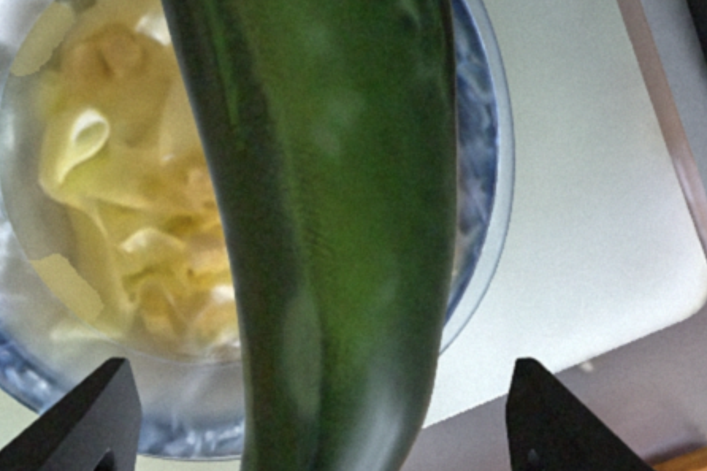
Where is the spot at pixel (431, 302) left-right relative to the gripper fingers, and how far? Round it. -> It comes to 2 cm to the right.
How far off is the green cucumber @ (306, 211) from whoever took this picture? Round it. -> Estimated at 12 cm.
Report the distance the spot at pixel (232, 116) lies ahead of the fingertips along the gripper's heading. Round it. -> Roughly 3 cm ahead of the tips.
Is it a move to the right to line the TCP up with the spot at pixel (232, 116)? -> No.
